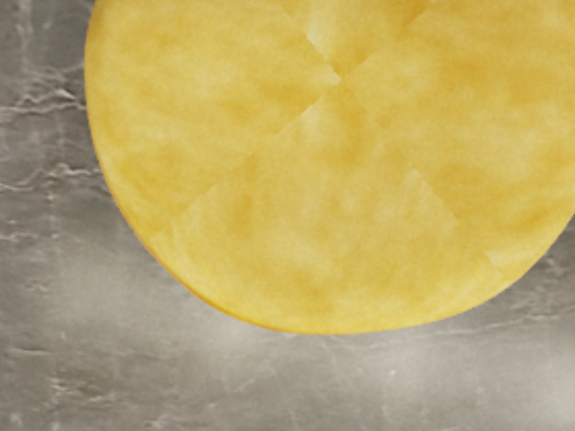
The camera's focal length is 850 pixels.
Comparing how far pixel (446, 304) and pixel (378, 386) are from the camera, the farther is pixel (378, 386).
The Euclidean distance from pixel (479, 361) to the round bun @ (281, 87) measures 10.8 cm.
In camera coordinates, the round bun @ (281, 87) has a depth of 15.0 cm.
The depth of pixel (442, 1) is 14.7 cm.
The distance from the camera to pixel (145, 295) is 22.5 cm.
The camera is separated from pixel (479, 361) by 22.5 cm.
